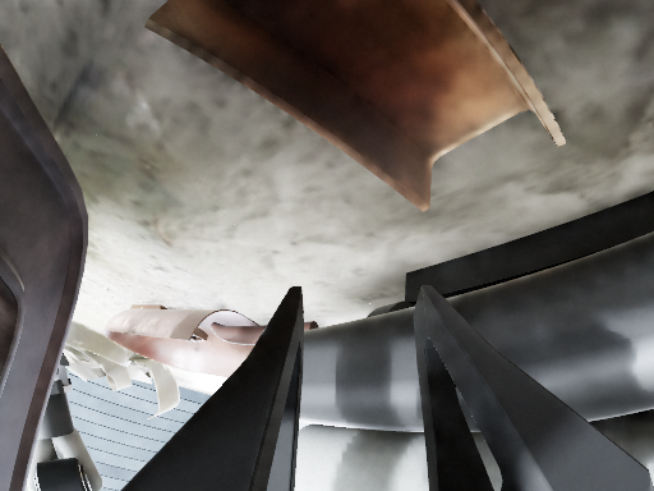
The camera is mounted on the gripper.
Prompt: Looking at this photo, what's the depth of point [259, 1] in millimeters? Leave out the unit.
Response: 94

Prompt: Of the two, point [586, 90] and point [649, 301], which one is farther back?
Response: point [586, 90]

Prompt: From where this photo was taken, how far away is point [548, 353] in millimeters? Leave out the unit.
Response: 101

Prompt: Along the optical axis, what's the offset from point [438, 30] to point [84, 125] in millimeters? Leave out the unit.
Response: 61

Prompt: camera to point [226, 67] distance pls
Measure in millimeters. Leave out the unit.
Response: 92

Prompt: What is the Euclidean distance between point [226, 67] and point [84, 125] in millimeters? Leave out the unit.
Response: 131

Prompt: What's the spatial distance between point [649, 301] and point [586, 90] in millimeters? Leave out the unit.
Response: 87

